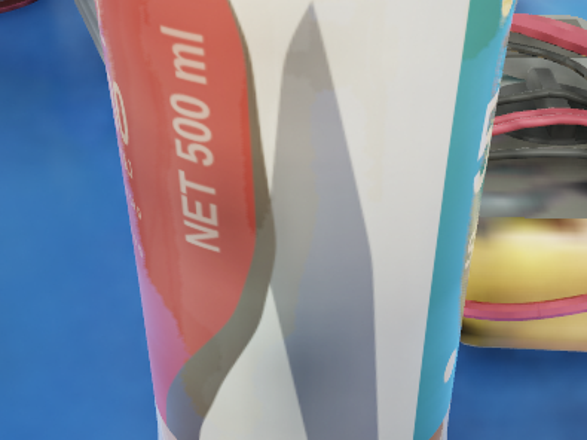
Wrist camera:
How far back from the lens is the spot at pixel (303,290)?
It's 137 millimetres away.
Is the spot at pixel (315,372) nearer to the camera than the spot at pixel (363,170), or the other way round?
The spot at pixel (363,170) sits closer.
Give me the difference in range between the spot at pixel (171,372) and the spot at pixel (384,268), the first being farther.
Something like 23 millimetres.
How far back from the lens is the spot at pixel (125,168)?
147 millimetres, roughly.
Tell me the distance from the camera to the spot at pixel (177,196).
About 135 millimetres.
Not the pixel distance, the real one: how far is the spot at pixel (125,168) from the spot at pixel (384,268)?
Roughly 43 millimetres in a straight line.
